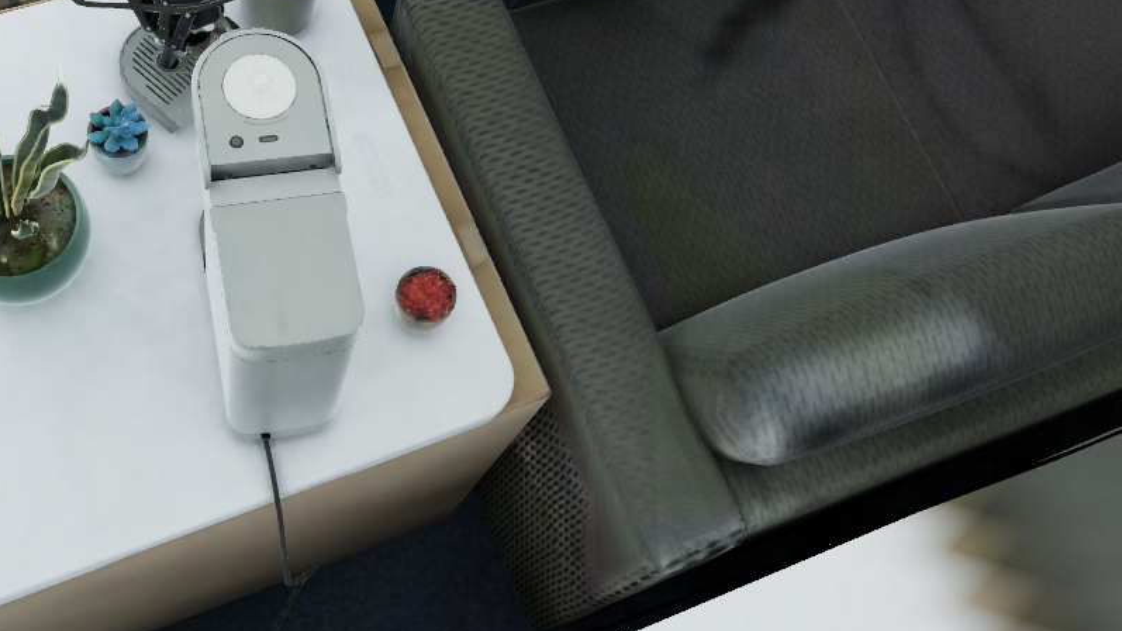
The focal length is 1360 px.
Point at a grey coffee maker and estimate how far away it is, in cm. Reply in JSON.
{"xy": [258, 235], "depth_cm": 109.5}
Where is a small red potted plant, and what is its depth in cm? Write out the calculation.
Position in the image: (414, 299)
Endpoints: (425, 266), (425, 332)
Size in pixels = 332 - 266 = 66 px
Actual size ≈ 6.6 cm
Distance = focal length * actual size / size in pixels = 1360 * 6.6 / 66 = 136.0 cm
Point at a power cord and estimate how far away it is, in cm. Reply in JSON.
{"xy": [306, 572], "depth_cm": 140.0}
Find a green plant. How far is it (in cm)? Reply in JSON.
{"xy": [6, 206], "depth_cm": 126.1}
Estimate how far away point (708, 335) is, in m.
1.462
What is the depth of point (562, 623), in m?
1.779
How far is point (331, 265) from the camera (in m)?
1.093
